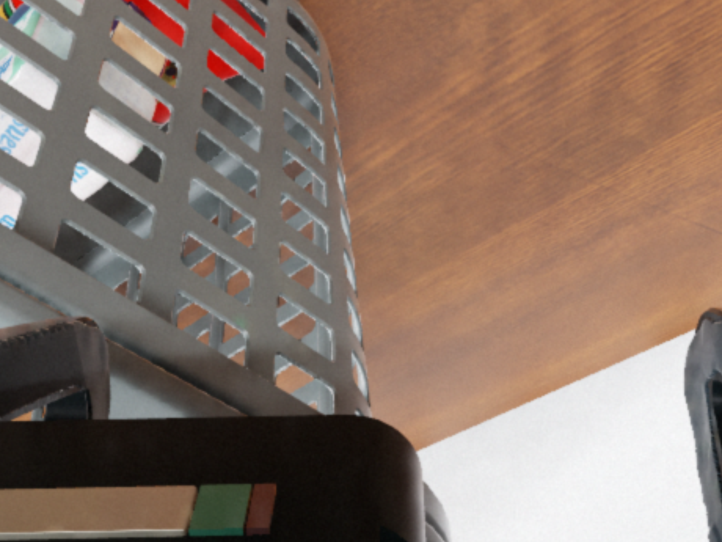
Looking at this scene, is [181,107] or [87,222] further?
[181,107]

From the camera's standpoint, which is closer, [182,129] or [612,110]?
[182,129]

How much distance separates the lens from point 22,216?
0.243 meters

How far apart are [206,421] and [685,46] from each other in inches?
17.57

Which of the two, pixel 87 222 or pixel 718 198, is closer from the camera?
pixel 87 222

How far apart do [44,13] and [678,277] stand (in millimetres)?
424

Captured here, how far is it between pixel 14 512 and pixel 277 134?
28.9 cm

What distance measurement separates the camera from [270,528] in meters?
0.070

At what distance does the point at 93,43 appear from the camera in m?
0.299

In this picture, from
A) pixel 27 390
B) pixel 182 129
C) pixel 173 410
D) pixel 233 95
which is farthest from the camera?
pixel 233 95

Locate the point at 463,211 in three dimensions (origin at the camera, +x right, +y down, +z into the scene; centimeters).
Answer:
(5.7, -3.3, 56.9)

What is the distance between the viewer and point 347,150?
1.767 feet

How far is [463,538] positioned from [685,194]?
0.908 ft

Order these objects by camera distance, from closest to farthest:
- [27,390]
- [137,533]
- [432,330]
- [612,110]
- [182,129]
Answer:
[137,533], [27,390], [182,129], [612,110], [432,330]

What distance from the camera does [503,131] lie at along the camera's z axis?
0.524 meters

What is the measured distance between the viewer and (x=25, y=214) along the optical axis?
24.4 cm

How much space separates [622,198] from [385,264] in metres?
0.141

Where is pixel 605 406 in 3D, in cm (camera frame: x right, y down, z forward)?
(15.6, 8.7, 65.9)

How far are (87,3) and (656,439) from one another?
0.442 meters

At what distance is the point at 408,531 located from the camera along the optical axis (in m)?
0.073

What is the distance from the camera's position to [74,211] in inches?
10.10

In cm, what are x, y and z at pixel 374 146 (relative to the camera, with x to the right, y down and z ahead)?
(0.7, -6.4, 53.6)

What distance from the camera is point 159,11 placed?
0.427 meters
